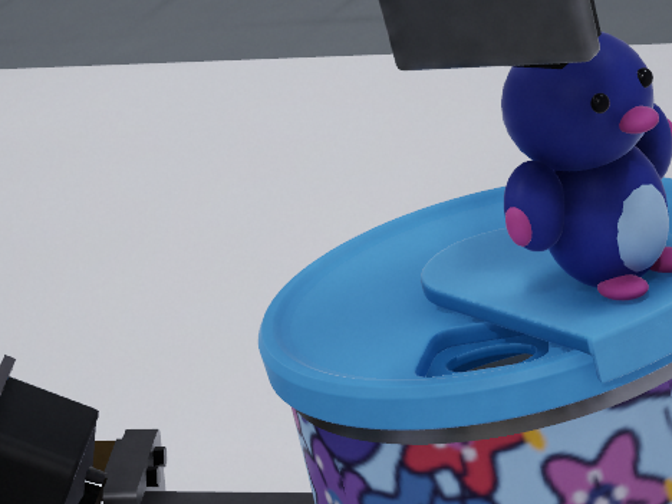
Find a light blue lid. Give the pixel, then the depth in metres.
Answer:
(589, 262), 0.538 metres

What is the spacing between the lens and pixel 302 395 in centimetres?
55.2

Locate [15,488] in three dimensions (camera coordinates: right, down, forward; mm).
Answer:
(-51, 38, 580)

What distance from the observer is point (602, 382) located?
1.745 feet

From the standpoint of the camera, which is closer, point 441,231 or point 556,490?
point 556,490

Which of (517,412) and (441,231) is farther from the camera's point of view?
(441,231)

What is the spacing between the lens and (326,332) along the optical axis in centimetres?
56.6

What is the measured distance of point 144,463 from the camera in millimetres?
646

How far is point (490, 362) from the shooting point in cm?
60.6

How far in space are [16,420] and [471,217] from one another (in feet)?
0.268

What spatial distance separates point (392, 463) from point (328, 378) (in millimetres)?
16

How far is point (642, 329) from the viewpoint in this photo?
1.746 ft

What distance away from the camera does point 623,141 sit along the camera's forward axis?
1.744 ft

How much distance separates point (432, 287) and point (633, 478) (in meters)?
0.045

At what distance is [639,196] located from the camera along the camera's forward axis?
21.09 inches

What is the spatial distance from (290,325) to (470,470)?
1.83 inches

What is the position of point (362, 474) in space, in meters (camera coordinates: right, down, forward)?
(0.004, 0.034, 0.552)
